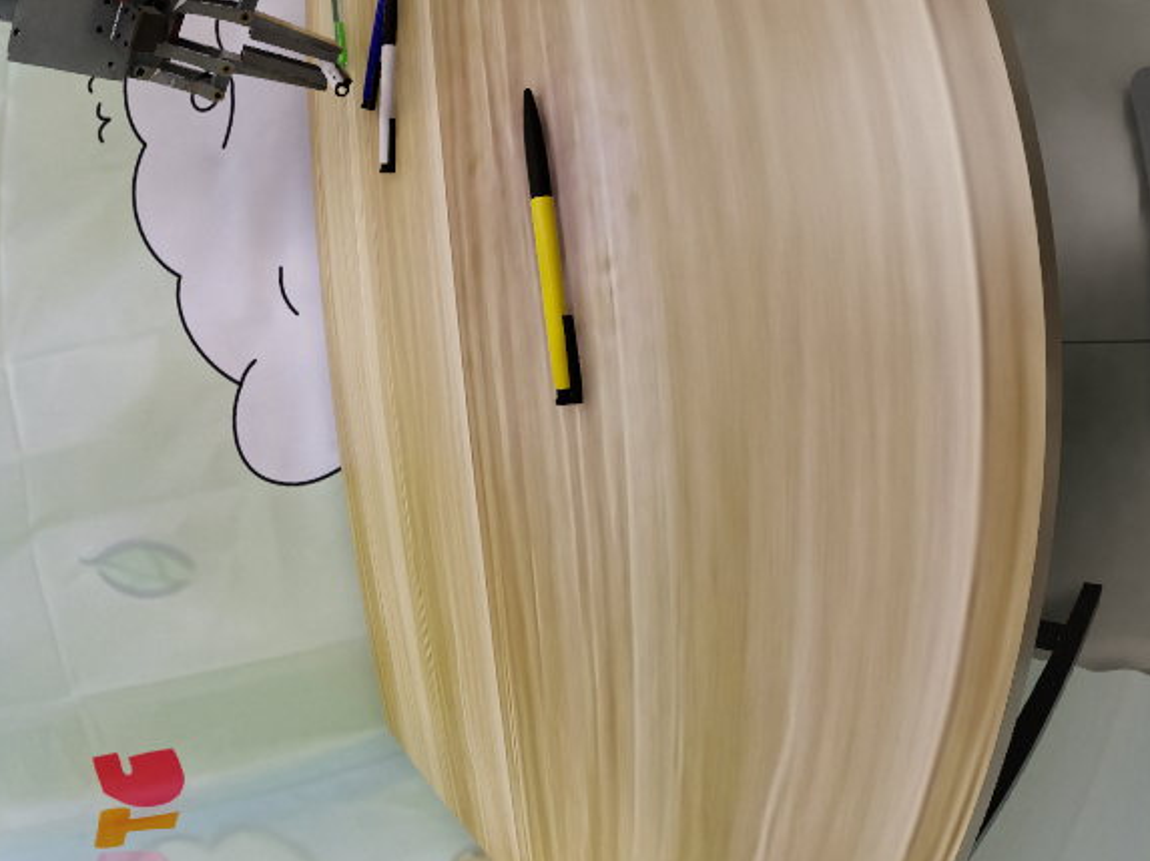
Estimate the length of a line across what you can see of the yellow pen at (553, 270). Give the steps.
Real size ≈ 14.0 cm
Edge pixels: (531, 90), (570, 405)
Size in the image = √((570 - 531)² + (405 - 90)²) = 317 px
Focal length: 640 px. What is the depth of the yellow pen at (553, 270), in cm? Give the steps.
Distance from the camera = focal length × real size / size in the image = 640 × 14.0 / 317 = 28.3 cm
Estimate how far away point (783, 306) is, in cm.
17.9
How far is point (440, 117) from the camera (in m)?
0.359
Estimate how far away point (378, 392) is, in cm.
50.4
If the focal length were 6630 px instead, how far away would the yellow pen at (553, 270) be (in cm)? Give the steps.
Distance from the camera = focal length × real size / size in the image = 6630 × 14.0 / 317 = 292.8 cm
